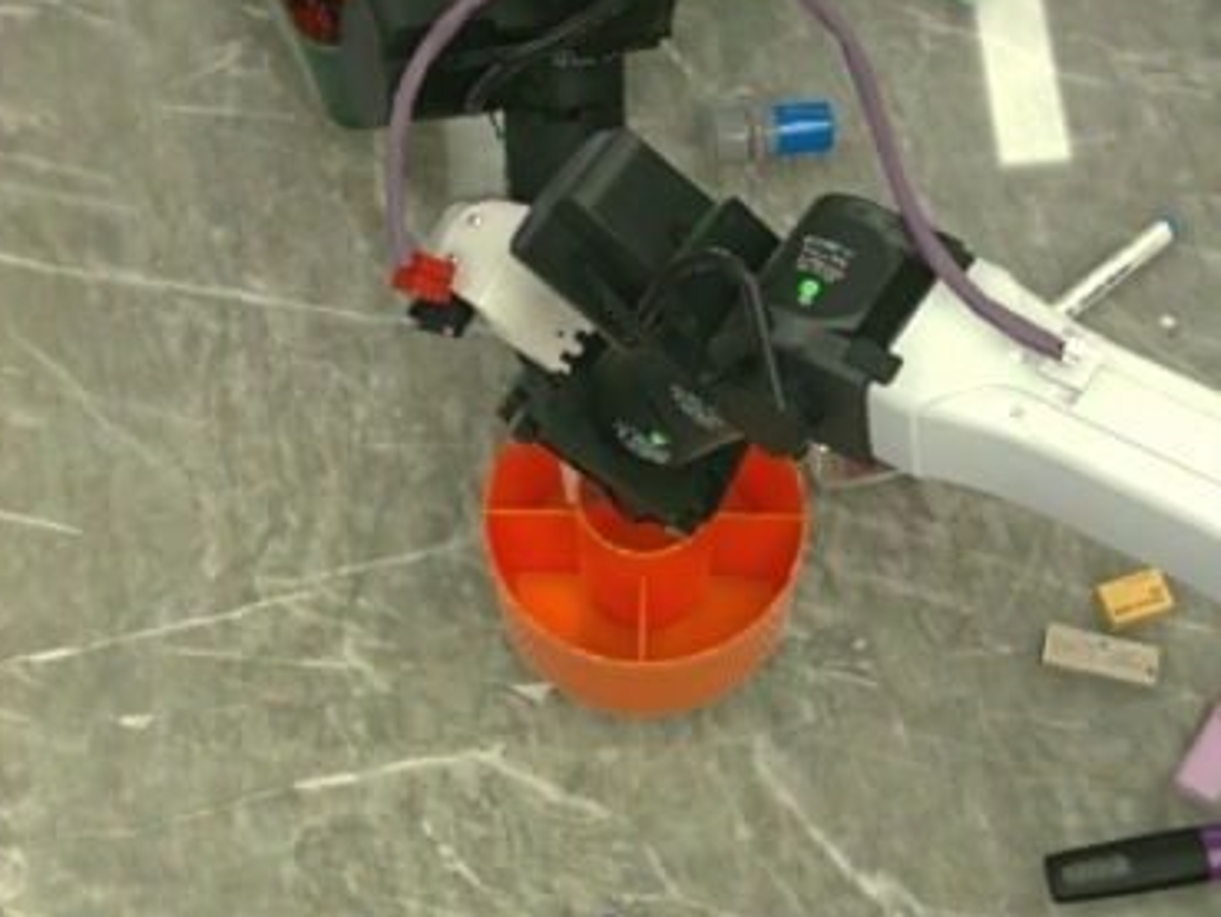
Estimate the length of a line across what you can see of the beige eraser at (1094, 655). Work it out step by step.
True span ≈ 5.6 cm
Edges: (1042, 644), (1157, 670)
Apparent span = √((1157 − 1042)² + (670 − 644)²) = 118 px
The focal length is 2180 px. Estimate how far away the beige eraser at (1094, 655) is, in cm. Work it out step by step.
Depth = focal length × true span / apparent span = 2180 × 5.6 / 118 = 103.5 cm
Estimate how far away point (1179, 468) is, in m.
0.68
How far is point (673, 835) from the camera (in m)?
1.04
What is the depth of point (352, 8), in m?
0.94
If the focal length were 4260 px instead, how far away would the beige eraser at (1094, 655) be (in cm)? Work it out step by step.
Depth = focal length × true span / apparent span = 4260 × 5.6 / 118 = 202.2 cm
